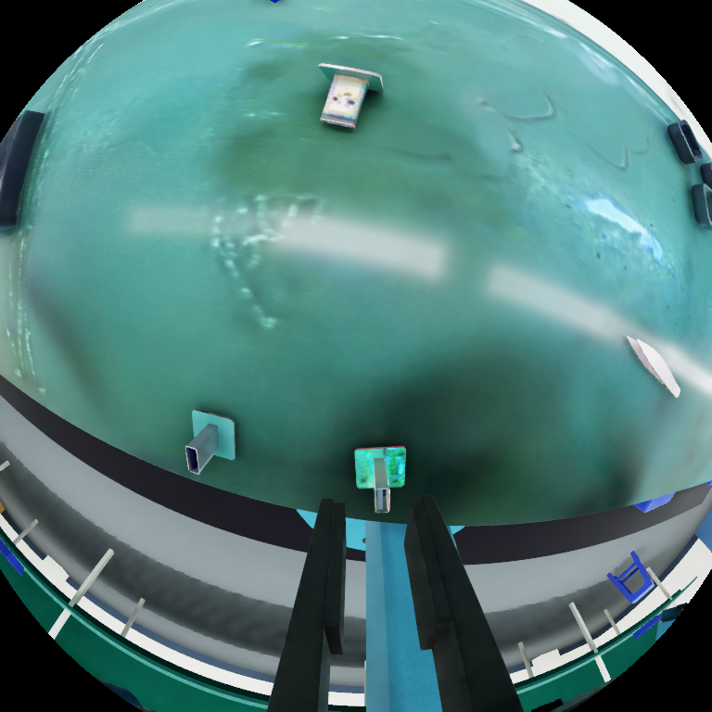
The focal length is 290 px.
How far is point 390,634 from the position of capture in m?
0.240

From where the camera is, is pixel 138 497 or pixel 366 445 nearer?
pixel 366 445

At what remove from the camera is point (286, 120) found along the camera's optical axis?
0.084 metres

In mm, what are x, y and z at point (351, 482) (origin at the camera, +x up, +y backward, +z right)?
(-59, -124, -2)

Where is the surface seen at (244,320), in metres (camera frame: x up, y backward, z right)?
(0.014, -0.106, -0.044)

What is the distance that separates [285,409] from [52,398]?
0.628 feet

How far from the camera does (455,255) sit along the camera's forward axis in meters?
0.098

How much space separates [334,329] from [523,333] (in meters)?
0.078

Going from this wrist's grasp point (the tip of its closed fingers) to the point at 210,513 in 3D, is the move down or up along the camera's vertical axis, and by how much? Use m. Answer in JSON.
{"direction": "down", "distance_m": 0.677}

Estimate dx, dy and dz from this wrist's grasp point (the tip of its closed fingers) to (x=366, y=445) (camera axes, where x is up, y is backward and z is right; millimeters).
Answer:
(15, -39, -2)

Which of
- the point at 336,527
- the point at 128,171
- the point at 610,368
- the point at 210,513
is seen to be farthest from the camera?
the point at 210,513

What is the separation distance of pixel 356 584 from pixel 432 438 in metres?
1.604

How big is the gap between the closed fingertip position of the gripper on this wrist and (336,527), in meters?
0.020

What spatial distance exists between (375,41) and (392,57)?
0.047 feet

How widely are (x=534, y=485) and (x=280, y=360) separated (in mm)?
147

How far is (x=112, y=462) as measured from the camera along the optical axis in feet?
3.400

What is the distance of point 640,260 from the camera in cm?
9.2

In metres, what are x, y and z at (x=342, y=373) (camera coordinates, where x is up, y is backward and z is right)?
(-0.007, -0.110, -0.005)

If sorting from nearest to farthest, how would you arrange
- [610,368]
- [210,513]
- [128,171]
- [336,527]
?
[336,527], [128,171], [610,368], [210,513]

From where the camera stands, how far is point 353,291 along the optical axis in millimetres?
102

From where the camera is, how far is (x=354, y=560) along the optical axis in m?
1.122

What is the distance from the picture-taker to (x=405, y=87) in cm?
7.9

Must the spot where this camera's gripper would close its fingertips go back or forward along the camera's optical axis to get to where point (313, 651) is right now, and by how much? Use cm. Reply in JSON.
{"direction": "back", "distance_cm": 4.8}

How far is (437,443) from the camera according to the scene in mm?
118

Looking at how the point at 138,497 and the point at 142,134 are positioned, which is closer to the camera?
the point at 142,134

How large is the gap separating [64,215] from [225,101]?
12.0 centimetres
